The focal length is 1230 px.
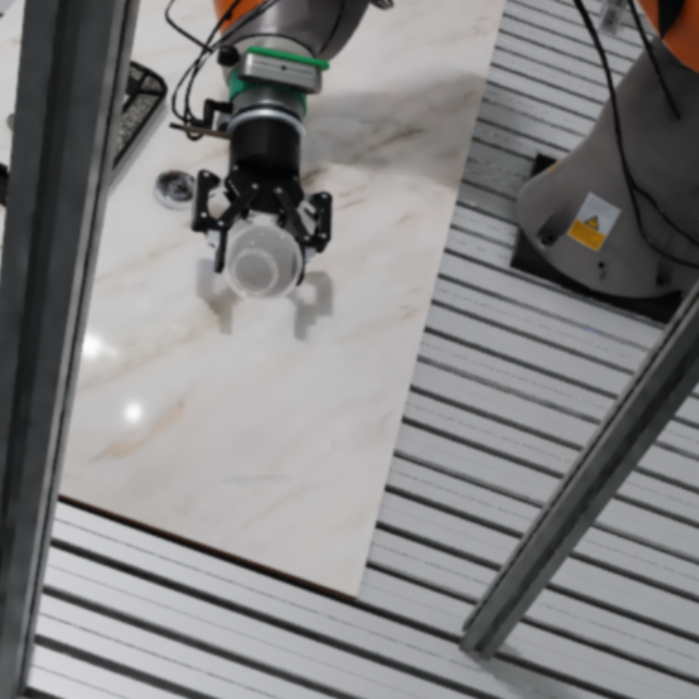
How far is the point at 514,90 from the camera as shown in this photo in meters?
1.69

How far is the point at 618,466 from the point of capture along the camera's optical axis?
0.89m

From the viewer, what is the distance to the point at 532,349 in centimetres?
137.4

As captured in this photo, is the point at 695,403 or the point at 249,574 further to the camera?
the point at 695,403

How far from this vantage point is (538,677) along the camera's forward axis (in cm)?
111.1

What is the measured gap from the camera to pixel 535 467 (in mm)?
1282

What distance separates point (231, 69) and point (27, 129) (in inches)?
30.19

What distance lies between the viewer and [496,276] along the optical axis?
143.7 centimetres

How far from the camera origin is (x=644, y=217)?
1.40 metres

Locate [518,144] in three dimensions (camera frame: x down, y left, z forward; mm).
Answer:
(-268, -220, 1612)

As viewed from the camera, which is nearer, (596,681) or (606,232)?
(596,681)

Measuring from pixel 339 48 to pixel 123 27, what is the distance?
0.87m

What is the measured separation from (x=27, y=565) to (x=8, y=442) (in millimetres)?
116

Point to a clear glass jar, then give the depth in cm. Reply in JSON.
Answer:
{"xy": [265, 270], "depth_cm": 118.3}

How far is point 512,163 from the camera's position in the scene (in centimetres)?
158.3

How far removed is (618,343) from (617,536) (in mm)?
267

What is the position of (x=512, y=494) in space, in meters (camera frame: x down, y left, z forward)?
(0.146, -0.164, 1.250)

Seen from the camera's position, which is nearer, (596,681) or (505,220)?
(596,681)
